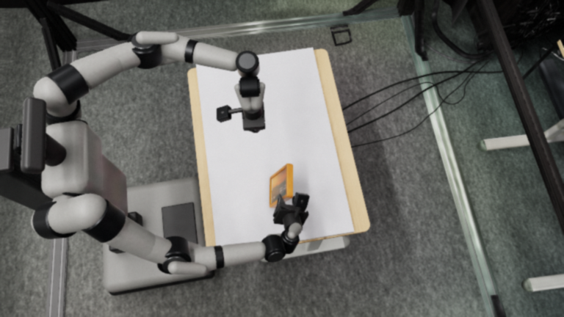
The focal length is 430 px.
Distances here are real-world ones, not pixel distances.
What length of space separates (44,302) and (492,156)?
2381mm

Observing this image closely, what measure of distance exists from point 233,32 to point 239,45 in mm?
92

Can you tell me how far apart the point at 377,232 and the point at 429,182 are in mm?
397

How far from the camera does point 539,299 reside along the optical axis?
2039 mm

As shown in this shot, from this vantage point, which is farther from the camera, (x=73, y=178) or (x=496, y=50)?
(x=496, y=50)

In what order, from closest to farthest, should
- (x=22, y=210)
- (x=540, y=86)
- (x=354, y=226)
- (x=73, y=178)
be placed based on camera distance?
(x=73, y=178) < (x=354, y=226) < (x=22, y=210) < (x=540, y=86)

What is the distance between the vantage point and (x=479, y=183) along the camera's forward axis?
2246mm

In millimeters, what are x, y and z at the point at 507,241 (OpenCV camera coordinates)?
(1127, 414, 2139)

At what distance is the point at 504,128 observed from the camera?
7.752ft

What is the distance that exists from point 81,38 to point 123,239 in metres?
1.969

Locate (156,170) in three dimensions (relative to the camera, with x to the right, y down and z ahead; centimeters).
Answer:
(-66.4, 6.4, 226.5)

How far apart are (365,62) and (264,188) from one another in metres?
1.270

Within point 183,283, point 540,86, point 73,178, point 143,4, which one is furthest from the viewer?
point 143,4

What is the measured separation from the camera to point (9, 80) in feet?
8.069

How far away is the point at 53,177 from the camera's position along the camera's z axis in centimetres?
104.6

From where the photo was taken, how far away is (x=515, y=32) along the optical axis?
2.387 meters

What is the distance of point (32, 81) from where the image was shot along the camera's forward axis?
245.8 centimetres

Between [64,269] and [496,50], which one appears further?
[64,269]

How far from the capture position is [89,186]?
107.2 centimetres

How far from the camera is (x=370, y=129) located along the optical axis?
2356 mm

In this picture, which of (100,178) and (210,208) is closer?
(100,178)

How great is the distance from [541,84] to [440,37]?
0.633m

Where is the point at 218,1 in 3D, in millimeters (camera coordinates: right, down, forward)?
(-397, -979, 2668)
